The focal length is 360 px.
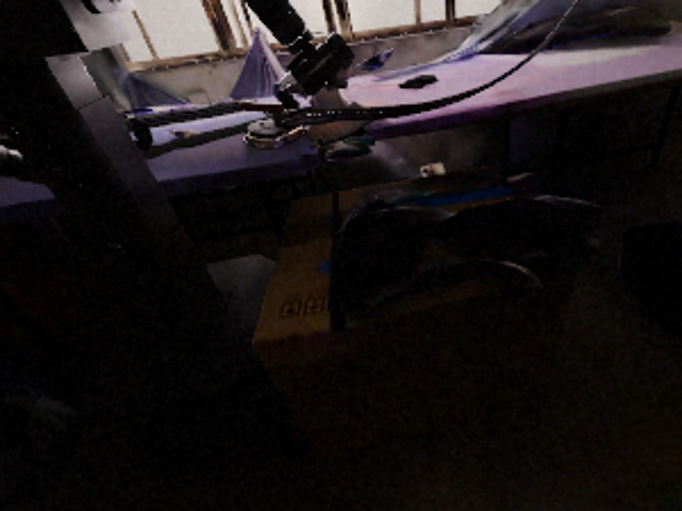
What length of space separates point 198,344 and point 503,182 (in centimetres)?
105.3

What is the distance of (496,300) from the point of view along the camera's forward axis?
77.1 centimetres

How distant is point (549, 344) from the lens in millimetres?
880

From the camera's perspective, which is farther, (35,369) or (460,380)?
(35,369)

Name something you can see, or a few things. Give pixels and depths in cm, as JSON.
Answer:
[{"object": "cardboard box", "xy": [348, 394], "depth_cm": 96.4}]

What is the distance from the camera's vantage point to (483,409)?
1062 mm

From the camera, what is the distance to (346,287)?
835 millimetres

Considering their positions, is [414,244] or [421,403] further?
[421,403]

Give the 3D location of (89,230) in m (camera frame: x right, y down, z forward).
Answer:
(-0.526, -0.067, 0.945)

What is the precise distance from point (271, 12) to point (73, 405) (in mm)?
1554

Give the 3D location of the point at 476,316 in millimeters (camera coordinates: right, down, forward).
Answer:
(338, 141, 801)

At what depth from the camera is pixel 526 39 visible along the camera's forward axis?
155.5cm

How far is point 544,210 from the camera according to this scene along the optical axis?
706 mm

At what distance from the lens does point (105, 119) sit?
0.86 meters

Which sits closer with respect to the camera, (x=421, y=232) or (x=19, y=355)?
(x=421, y=232)

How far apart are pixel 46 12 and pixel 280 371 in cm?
77.4

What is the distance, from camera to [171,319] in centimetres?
108.5

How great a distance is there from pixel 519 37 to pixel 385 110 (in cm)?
126.9
